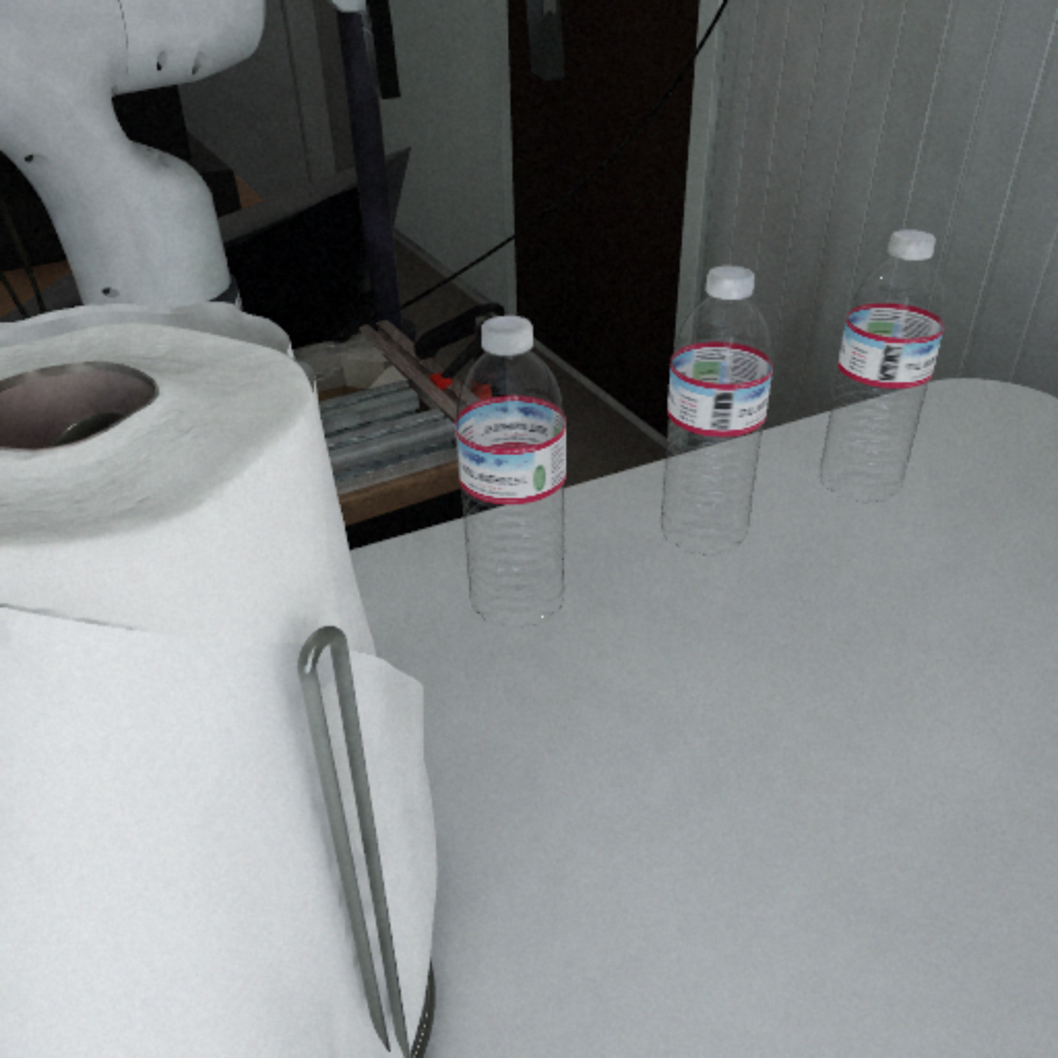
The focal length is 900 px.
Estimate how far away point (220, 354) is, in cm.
24.8
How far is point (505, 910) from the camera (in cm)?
41.9
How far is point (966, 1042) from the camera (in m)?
0.37
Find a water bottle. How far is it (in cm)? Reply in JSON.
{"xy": [860, 424], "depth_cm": 65.1}
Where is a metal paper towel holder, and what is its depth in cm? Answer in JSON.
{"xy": [339, 666], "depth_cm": 22.8}
